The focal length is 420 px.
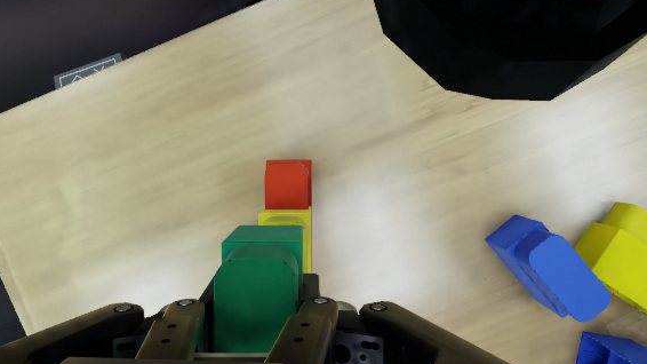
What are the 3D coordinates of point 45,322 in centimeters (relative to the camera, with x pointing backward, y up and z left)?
(-33.2, -11.3, 22.4)

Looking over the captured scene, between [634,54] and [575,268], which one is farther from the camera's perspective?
[634,54]

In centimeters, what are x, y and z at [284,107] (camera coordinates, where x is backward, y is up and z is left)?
(-32.4, 5.8, 3.1)

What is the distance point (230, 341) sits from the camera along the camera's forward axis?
0.14 meters

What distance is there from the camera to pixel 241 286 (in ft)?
0.46

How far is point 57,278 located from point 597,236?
416mm

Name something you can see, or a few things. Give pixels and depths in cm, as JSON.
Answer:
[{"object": "small blue block", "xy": [513, 242], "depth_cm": 29.6}, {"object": "red block", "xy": [290, 187], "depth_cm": 26.9}]

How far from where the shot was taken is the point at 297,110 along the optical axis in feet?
1.06

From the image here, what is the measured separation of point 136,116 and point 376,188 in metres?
0.20

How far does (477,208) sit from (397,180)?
66 millimetres

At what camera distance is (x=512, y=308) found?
1.103 ft

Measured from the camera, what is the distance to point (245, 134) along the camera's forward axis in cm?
32.5

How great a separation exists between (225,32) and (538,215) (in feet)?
0.92

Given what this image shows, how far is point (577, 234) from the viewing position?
1.093 feet

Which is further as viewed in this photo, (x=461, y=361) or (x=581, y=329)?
(x=581, y=329)

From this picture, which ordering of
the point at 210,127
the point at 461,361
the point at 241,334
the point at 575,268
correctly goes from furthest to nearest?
1. the point at 210,127
2. the point at 575,268
3. the point at 241,334
4. the point at 461,361

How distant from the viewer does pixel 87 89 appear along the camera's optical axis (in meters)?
0.32

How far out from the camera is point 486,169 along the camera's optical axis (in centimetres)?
32.9
